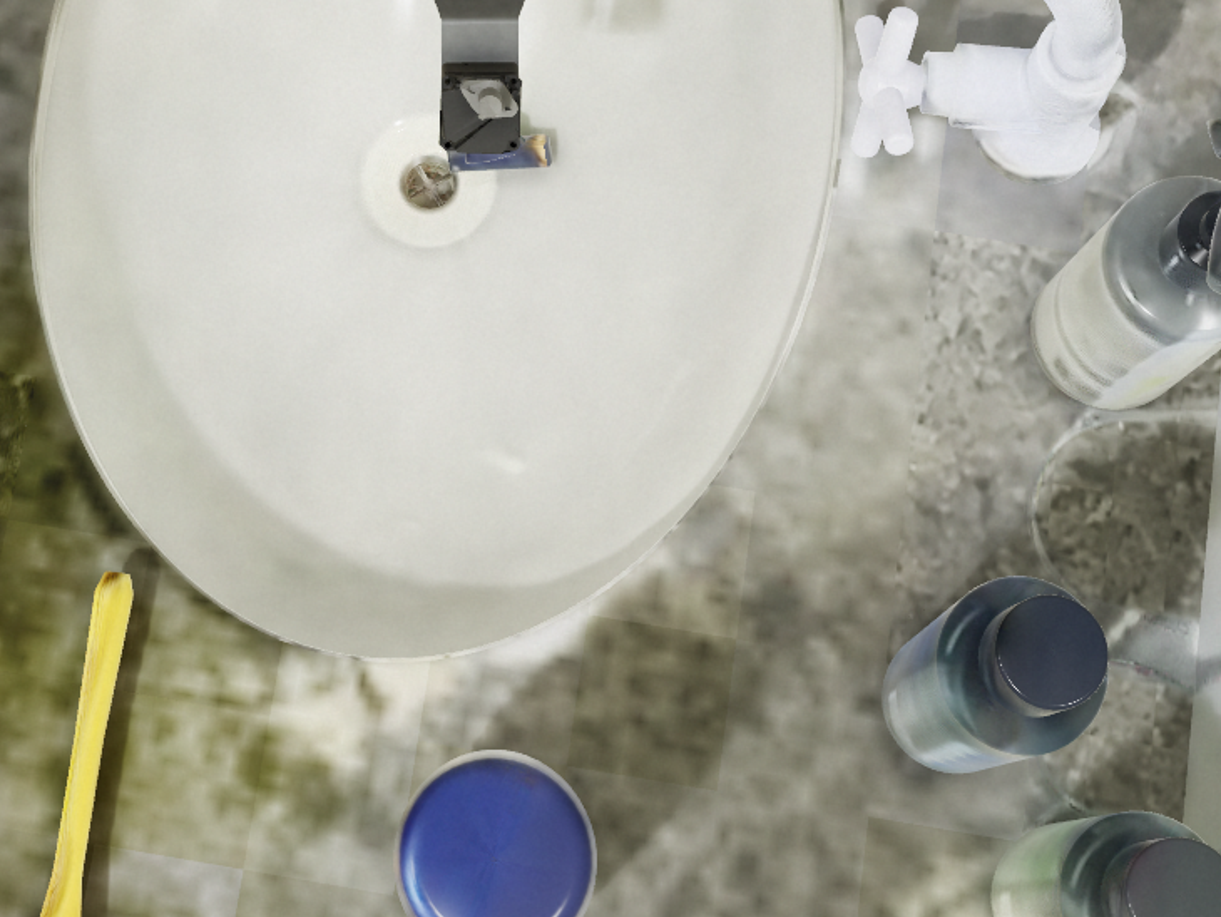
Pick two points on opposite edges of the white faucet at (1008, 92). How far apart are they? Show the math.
Physical span ~ 5.7 cm
Edges: (923, 69), (1098, 117)
Span in the image = sqrt((1098 - 923)**2 + (117 - 69)**2) = 181 px
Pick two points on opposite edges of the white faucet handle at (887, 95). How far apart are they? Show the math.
Physical span ~ 4.4 cm
Edges: (886, 148), (890, 11)
Span in the image = sqrt((890 - 886)**2 + (148 - 11)**2) = 137 px
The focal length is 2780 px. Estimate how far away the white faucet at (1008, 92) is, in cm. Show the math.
Depth = focal length * physical span / span in the image = 2780 * 5.7 / 181 = 87.5 cm
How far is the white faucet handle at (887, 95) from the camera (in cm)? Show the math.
Depth = focal length * physical span / span in the image = 2780 * 4.4 / 137 = 89.3 cm
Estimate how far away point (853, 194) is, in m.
0.935
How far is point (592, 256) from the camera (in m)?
1.069
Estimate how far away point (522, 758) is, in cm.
74.7
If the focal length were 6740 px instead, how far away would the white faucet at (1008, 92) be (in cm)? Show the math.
Depth = focal length * physical span / span in the image = 6740 * 5.7 / 181 = 212.3 cm
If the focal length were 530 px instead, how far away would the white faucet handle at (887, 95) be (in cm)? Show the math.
Depth = focal length * physical span / span in the image = 530 * 4.4 / 137 = 17.0 cm
